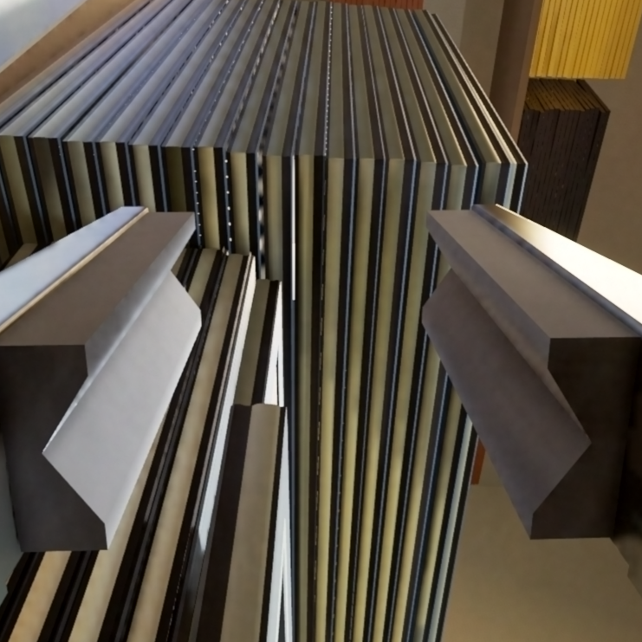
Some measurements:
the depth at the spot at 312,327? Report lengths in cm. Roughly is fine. Approx. 31 centimetres.
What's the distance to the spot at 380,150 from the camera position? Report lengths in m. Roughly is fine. Approx. 0.27 metres.
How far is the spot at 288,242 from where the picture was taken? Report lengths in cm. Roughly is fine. Approx. 29 centimetres.
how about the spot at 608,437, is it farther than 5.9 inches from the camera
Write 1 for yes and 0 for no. 0
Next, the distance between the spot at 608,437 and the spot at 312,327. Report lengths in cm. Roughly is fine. Approx. 25 centimetres.
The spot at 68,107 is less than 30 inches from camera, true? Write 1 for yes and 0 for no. 1
